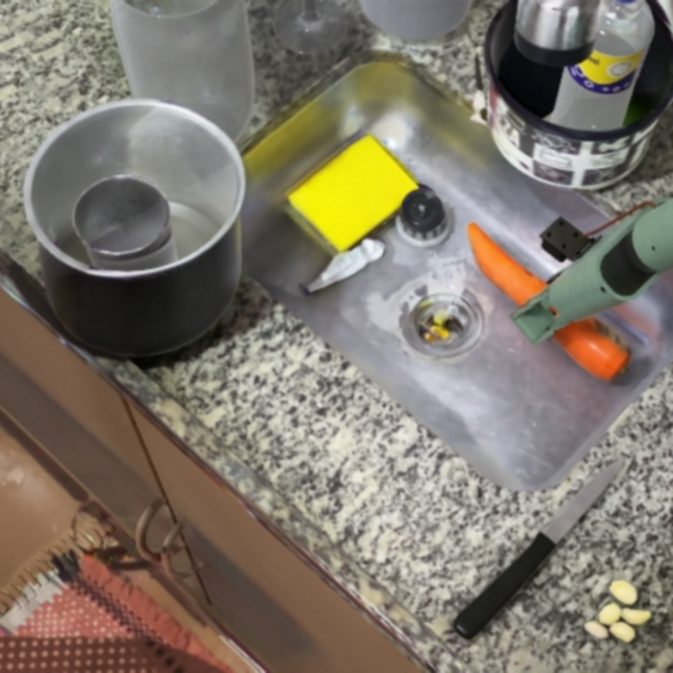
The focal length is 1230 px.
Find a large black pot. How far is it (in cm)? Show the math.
Location: (170, 304)
Edges: (134, 99), (134, 355)
Span in pixels = 355 - 99 = 256 px
Real span: about 19.6 cm
Distance from the camera = focal length * real span / span in pixels = 1230 * 19.6 / 256 = 94.2 cm
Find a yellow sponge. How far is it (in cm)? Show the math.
Location: (372, 194)
Edges: (309, 234), (395, 162)
Span in pixels = sqrt((395 - 309)^2 + (234 - 162)^2) = 112 px
Real span: about 11.0 cm
Distance from the camera = focal length * real span / span in pixels = 1230 * 11.0 / 112 = 120.8 cm
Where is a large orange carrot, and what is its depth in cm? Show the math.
Location: (588, 337)
Edges: (579, 364), (611, 328)
Span in pixels = sqrt((611 - 579)^2 + (364 - 328)^2) = 48 px
Real span: about 4.3 cm
Distance from the camera = focal length * real span / span in pixels = 1230 * 4.3 / 48 = 110.2 cm
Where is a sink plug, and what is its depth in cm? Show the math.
Location: (431, 216)
Edges: (411, 243), (437, 196)
Span in pixels = sqrt((437 - 411)^2 + (243 - 196)^2) = 54 px
Real span: about 5.1 cm
Distance from the camera = focal length * real span / span in pixels = 1230 * 5.1 / 54 = 116.2 cm
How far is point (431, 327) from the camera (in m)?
1.17
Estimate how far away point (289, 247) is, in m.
1.18
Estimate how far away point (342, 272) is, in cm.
115.7
